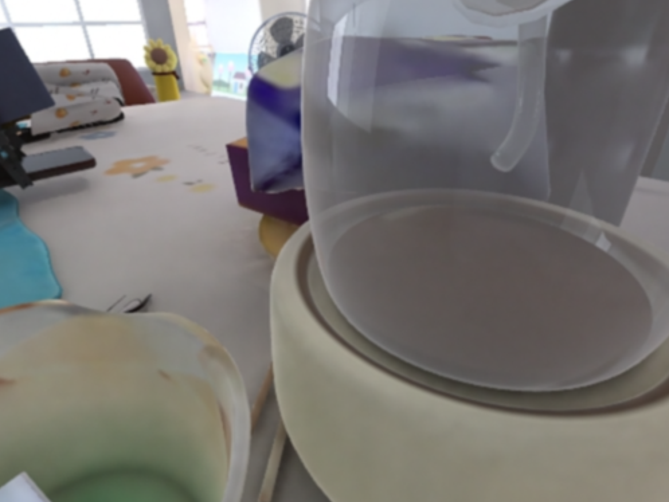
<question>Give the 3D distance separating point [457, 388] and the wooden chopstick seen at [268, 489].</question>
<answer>About 10.5cm</answer>
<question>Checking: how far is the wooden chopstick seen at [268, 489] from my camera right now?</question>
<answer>About 17.0cm</answer>
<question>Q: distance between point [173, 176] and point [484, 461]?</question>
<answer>About 55.1cm</answer>
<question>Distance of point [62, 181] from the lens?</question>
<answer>About 53.6cm</answer>
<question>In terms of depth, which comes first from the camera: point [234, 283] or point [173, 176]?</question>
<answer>Point [234, 283]</answer>
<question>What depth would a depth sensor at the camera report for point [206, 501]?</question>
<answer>About 15.4cm</answer>
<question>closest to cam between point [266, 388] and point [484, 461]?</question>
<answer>Point [484, 461]</answer>
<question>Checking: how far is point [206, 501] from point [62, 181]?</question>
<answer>About 55.5cm</answer>
